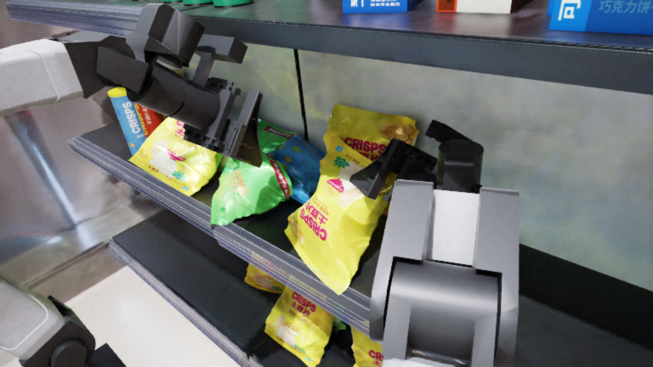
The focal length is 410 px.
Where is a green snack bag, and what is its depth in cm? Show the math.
Pixel: (233, 189)
Opposite edges: (210, 212), (284, 169)
Size in the image = √((284 - 210)² + (212 - 169)²) = 86 px
True size ≈ 18.9 cm
Distance from the camera = focal length × true size / size in the image = 410 × 18.9 / 86 = 90.1 cm
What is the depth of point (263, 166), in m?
0.89
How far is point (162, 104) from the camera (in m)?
0.50
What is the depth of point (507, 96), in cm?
64.6
